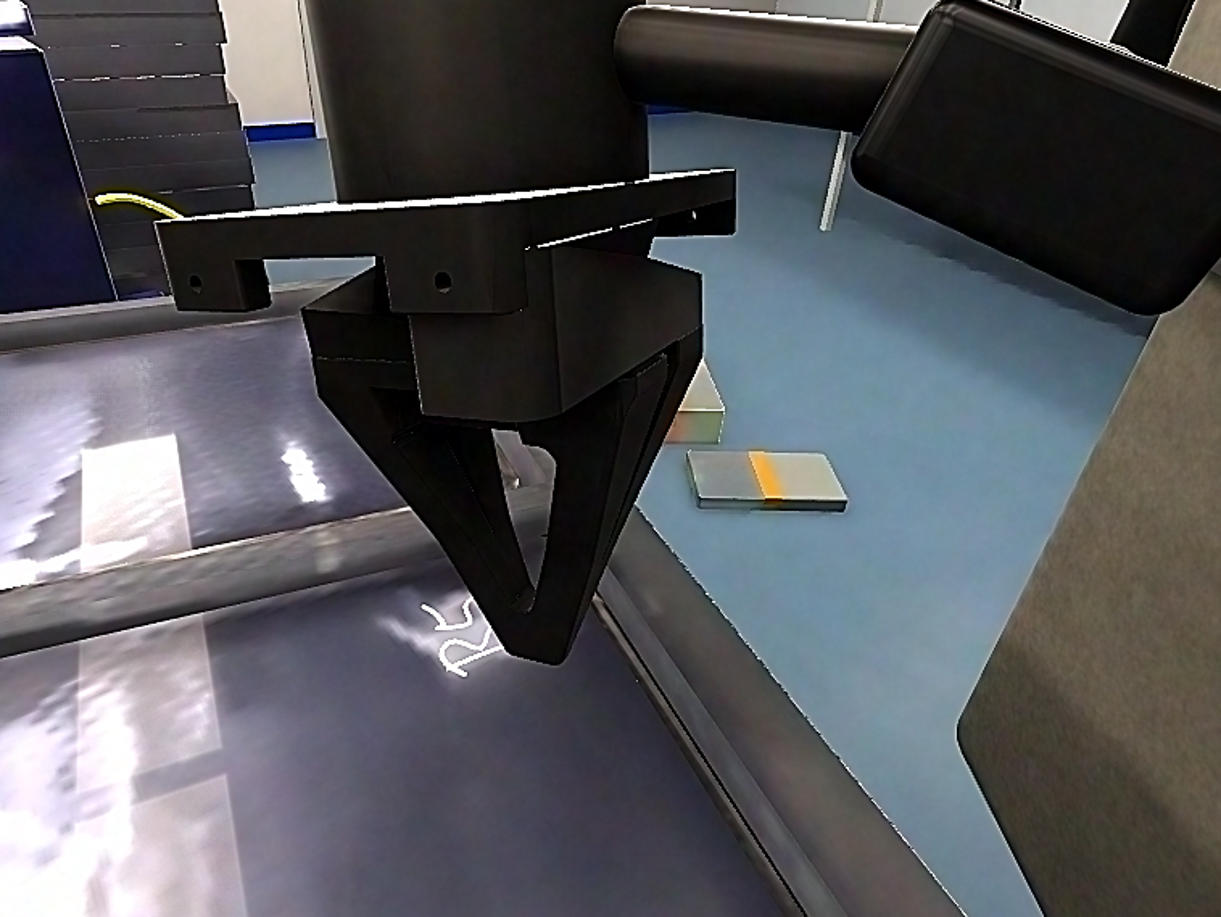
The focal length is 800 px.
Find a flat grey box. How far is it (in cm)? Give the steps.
Pixel: (703, 492)
Edge pixels: (689, 479), (839, 482)
Apparent size = √((839 − 689)² + (482 − 479)²) = 150 px
Physical size ≈ 40.8 cm
Depth = focal length × physical size / apparent size = 800 × 40.8 / 150 = 217.6 cm
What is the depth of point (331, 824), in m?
0.170
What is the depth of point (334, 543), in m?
0.228
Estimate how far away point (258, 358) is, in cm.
34.8
